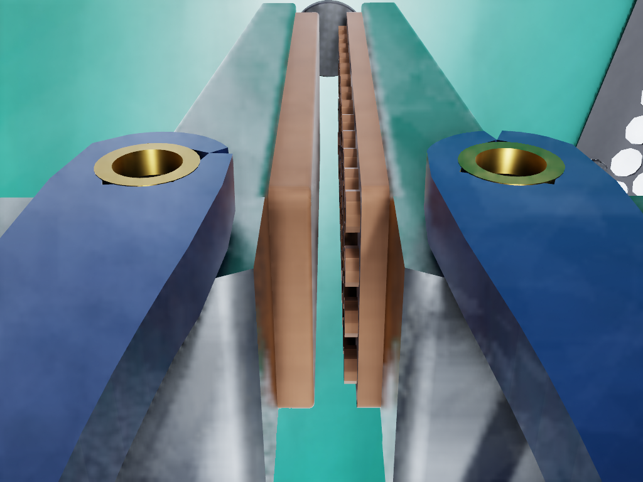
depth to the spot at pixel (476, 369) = 4.5cm
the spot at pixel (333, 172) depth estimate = 24.2cm
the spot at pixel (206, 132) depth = 6.1cm
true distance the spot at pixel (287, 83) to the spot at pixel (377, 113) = 1.2cm
